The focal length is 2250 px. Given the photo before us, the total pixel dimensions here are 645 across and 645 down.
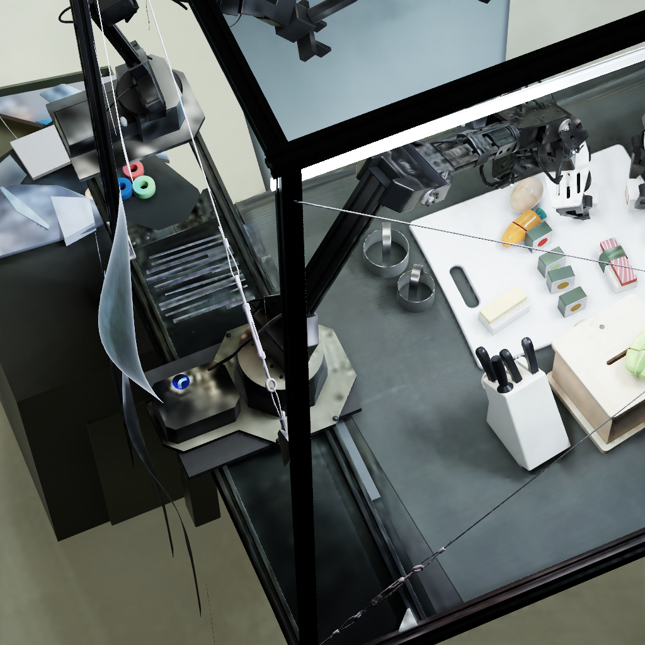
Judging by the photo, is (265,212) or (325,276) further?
(265,212)

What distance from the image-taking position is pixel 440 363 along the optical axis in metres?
3.31

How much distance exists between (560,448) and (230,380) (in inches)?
18.99

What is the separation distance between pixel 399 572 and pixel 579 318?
49.3 centimetres

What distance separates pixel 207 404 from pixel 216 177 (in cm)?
42.8

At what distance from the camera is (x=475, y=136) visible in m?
3.12

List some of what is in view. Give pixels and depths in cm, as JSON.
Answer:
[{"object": "rectangular block", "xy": [502, 323], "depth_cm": 331.6}, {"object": "smaller round metal utensil", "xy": [413, 303], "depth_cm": 333.3}]

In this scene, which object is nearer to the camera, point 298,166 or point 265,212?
point 298,166

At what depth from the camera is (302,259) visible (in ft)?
6.96

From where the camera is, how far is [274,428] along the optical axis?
3.23 m

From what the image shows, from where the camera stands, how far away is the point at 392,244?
11.212 feet

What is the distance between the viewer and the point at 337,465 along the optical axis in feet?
10.62

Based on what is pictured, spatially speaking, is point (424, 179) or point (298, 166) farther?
point (424, 179)

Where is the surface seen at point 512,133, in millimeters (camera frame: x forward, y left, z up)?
(3156, -266, 265)

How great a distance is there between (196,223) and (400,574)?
663mm

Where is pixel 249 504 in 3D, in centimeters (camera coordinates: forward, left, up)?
(321.0, 10.4, -26.0)

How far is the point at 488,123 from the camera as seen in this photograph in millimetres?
3196

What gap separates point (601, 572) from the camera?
316.4cm
